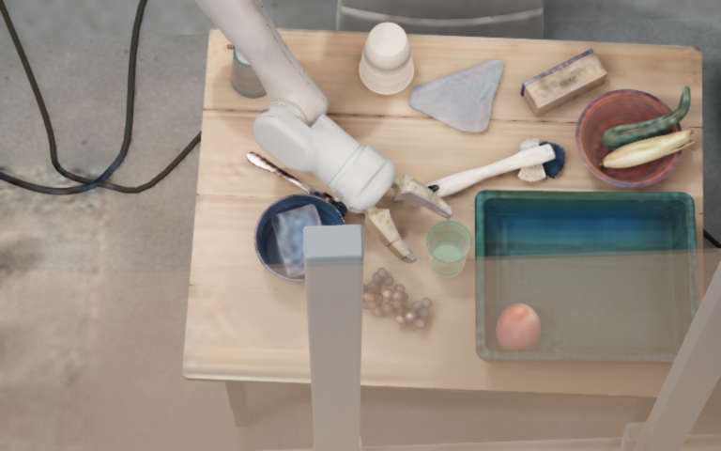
Range to the grey towel at (467, 89)? 3.05 m.
Looking at this photo, what's the depth of the eraser at (570, 74)? 3.03 m.
Give me the depth of the green cucumber at (636, 130). 2.97 m.
How much distance separates the camera from pixel (251, 147)? 3.03 m.
Tell me the distance from the viewpoint to the white dish brush at (548, 161). 2.99 m.
I want to know how far the yellow banana at (618, 159) is from the camera. 2.97 m.
what is distance of pixel (426, 220) to the camera 2.98 m.
Tell me the distance from the camera to pixel (353, 165). 2.86 m.
